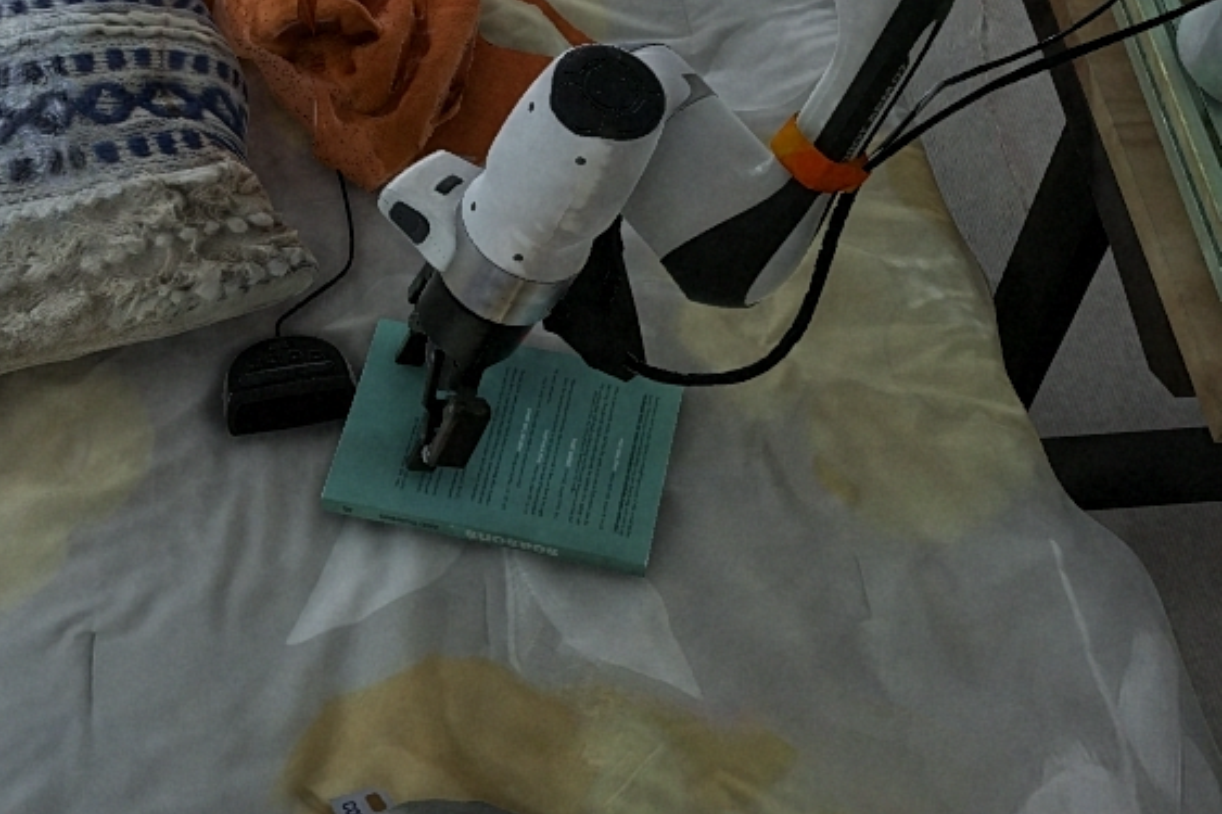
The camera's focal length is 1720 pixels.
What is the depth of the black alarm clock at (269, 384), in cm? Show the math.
Real span ≈ 9.6 cm
Opposite edges: (223, 392), (353, 371)
Apparent span = √((353 − 223)² + (392 − 371)²) = 132 px
Depth = focal length × real span ÷ apparent span = 1720 × 9.6 ÷ 132 = 125.1 cm
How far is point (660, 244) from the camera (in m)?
1.075
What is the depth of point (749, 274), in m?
1.050
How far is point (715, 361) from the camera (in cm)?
130.6
